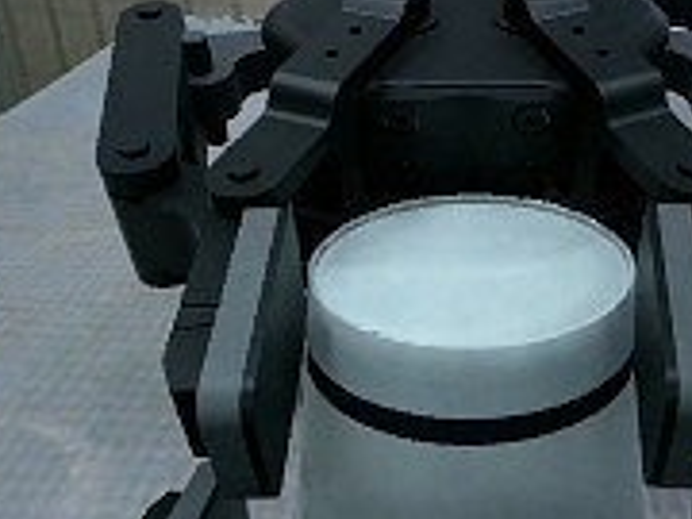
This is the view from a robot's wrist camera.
* **the spot at (228, 197) depth (from camera) (mm):** 135
* **deeper of the spot at (128, 420) and the spot at (624, 86):** spot at (128, 420)
* **closer: the spot at (271, 344) or the spot at (540, 140):** spot at (271, 344)
* **d(the spot at (509, 494), the spot at (128, 420)) (mm):** 310
* **deeper object, the spot at (209, 140) vs the spot at (509, 494):** spot at (209, 140)
